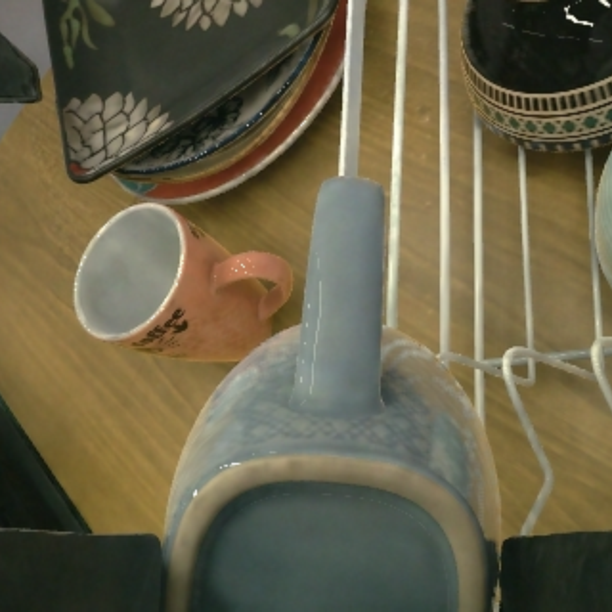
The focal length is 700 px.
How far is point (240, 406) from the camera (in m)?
0.112
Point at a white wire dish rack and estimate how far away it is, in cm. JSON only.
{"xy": [444, 354], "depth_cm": 24.0}
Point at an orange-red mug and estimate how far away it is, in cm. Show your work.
Location: (184, 312)
Endpoints: (150, 355), (205, 233)
Span in pixels = √((205 - 150)² + (355 - 233)²) = 134 px
Real span ≈ 6.3 cm
Distance from the camera = focal length · real span / span in pixels = 700 · 6.3 / 134 = 32.9 cm
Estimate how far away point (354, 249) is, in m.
0.119
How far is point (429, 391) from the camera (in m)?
0.123
